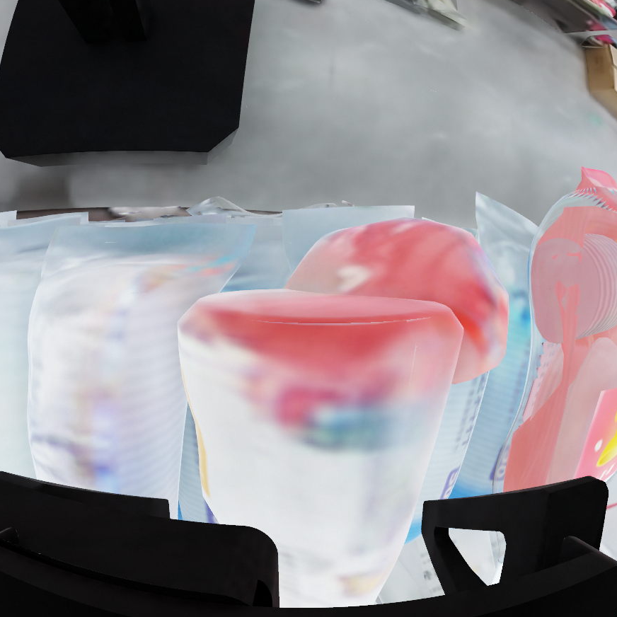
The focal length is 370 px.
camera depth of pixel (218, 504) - 13.1 centimeters
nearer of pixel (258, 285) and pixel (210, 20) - pixel (258, 285)
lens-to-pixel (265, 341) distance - 9.4 centimeters
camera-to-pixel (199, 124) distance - 69.9 centimeters
